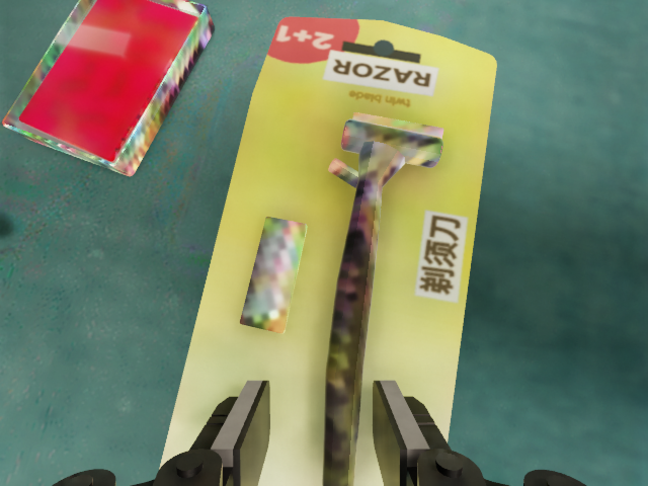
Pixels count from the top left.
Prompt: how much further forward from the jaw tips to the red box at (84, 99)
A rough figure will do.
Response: 11 centimetres

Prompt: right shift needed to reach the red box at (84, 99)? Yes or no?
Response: No

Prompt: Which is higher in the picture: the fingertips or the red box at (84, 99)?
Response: The red box at (84, 99)

